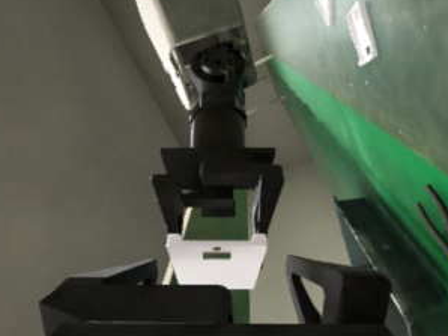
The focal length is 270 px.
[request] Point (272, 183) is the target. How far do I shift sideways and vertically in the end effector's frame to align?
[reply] The sideways and vertical offset from the gripper's axis to point (272, 183) is 43 mm to the right and 47 mm up.
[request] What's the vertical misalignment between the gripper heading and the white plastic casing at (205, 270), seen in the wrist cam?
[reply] From the hand camera's perspective, the white plastic casing at (205, 270) is offset from the gripper centerline by 16 mm down.
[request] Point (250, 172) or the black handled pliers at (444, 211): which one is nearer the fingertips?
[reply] Looking at point (250, 172) and the black handled pliers, the one closer to the robot's fingers is point (250, 172).
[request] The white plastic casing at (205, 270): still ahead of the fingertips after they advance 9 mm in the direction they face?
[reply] yes
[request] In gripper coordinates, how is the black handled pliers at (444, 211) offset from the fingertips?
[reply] Measured from the fingertips in the gripper's own frame, the black handled pliers at (444, 211) lie 313 mm to the right, 23 mm down and 194 mm forward.
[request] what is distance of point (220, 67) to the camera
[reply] Seen from the camera, point (220, 67) lies at a depth of 278 mm.
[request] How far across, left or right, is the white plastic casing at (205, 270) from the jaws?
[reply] Taken left-right from the claw, the white plastic casing at (205, 270) is located 13 mm to the left.
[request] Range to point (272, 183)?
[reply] The z-distance from the camera to point (272, 183) is 226 mm.
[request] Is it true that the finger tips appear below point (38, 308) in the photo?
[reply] No.
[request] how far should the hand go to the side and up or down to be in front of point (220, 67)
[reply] Aligning the claw with point (220, 67) in the end effector's frame takes 1 mm to the left and 151 mm up.
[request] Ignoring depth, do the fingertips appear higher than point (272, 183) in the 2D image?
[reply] No.
